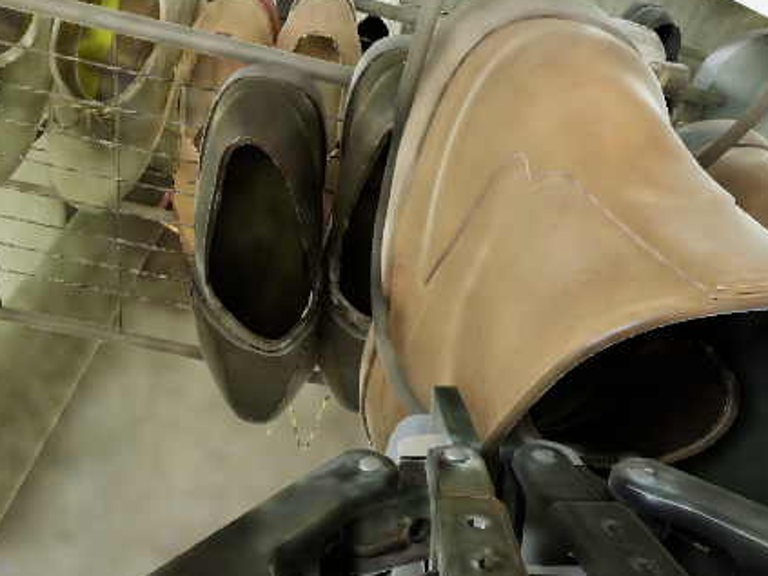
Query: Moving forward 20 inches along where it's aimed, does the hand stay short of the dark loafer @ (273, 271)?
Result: no
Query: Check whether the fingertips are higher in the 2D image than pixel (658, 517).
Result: yes
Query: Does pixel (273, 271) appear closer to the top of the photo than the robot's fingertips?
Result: yes
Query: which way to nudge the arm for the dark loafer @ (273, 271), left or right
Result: left
